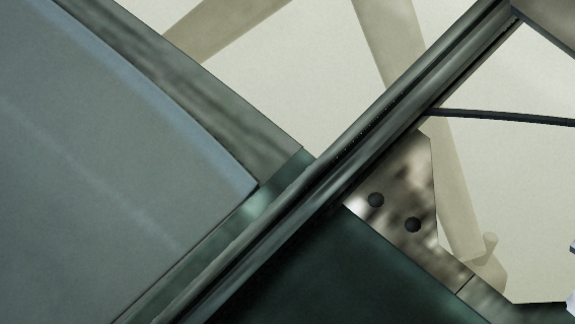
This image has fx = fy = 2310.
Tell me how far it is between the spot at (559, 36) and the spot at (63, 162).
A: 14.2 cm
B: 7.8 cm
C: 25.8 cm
C
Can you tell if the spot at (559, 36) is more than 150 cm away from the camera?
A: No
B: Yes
A
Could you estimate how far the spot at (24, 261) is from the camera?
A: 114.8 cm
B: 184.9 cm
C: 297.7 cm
A
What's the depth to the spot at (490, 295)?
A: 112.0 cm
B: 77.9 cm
A
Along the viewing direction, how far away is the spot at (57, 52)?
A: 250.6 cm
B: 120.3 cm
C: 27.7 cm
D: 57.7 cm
B
